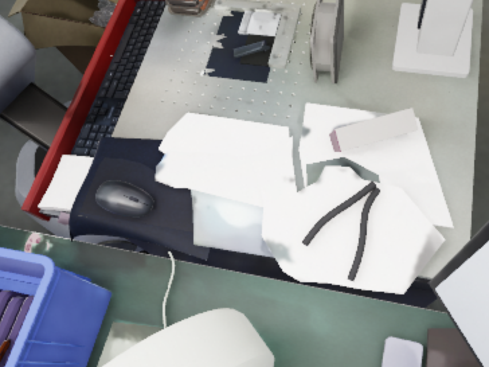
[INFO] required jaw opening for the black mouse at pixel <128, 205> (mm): 56
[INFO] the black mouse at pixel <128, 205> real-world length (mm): 95
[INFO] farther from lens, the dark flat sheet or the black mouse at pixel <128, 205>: dark flat sheet
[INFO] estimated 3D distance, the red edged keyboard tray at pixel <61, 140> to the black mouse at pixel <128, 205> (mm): 285
